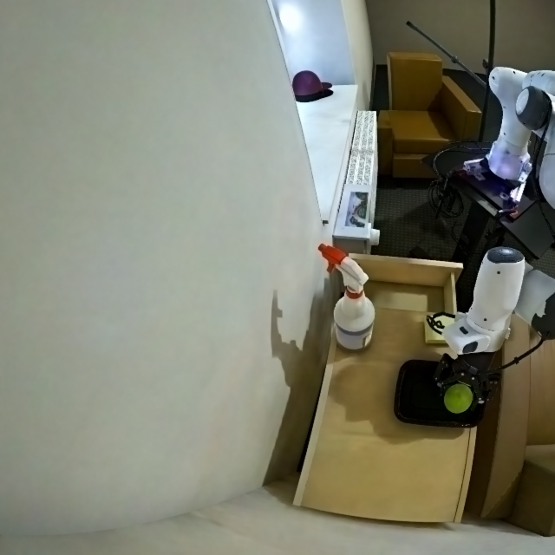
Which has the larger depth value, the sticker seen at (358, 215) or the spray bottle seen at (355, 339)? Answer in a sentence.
Of the sticker seen at (358, 215) and the spray bottle seen at (355, 339), the one sitting further away is the sticker.
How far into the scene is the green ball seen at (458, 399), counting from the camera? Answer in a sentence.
From where the picture was taken, the green ball seen at (458, 399) is about 18.9 inches away.
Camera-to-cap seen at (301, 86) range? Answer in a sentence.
The cap seen at (301, 86) appears at a camera distance of 52.0 inches.
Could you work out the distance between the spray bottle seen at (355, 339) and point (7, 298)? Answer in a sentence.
The actual distance between the spray bottle seen at (355, 339) and point (7, 298) is close to 23.0 inches.
